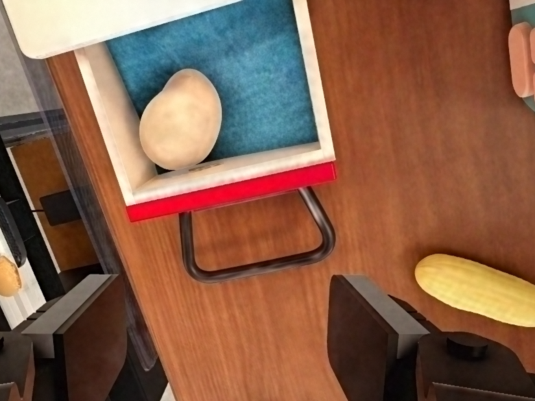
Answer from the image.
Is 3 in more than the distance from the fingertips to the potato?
no
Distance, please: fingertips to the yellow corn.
Around 9.7 in to the yellow corn.
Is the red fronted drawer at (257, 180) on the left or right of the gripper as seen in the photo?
My answer: right.
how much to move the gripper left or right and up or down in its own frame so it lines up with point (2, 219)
The gripper should go 6.8 in left and 0.6 in down.
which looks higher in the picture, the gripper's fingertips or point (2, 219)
In the picture, point (2, 219) appears higher than the gripper's fingertips.
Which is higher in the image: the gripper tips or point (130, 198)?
In the image, point (130, 198) appears higher than the gripper tips.
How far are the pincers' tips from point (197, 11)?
5.7 in.
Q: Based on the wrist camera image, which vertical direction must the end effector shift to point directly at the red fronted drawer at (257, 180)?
Direction: up.
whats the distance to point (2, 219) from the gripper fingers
11.8 in away.
